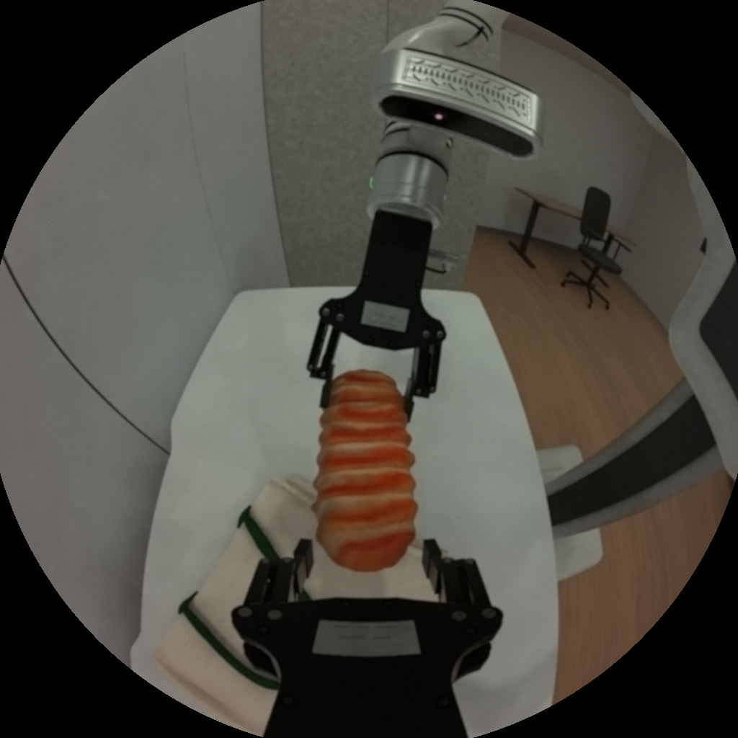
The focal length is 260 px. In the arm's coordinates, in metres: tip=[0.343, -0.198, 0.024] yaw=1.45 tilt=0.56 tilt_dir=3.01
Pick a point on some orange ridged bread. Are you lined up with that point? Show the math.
Orange ridged bread: at (358, 463)
Where the gripper would land: (367, 553)
Offset right in the picture ≈ -0.006 m
Offset up in the picture ≈ 0.057 m
Picture right, in the arm's axes = (cos(yaw), sin(yaw)) = (cos(1.45), sin(1.45)) = (0.121, 0.993)
Picture up, in the arm's axes = (-sin(yaw), cos(yaw)) = (-0.993, 0.121)
Move = offset right × picture right + offset up × picture up = -0.006 × (0.121, 0.993) + 0.057 × (-0.993, 0.121) = (-0.057, 0.001) m
Goal = tip + move = (0.343, -0.198) + (-0.057, 0.001) = (0.286, -0.197) m
Distance to move = √((-0.057)² + 0.001²) = 0.057 m
Lined up (within 0.02 m)? 0.057 ≥ 0.02, so no
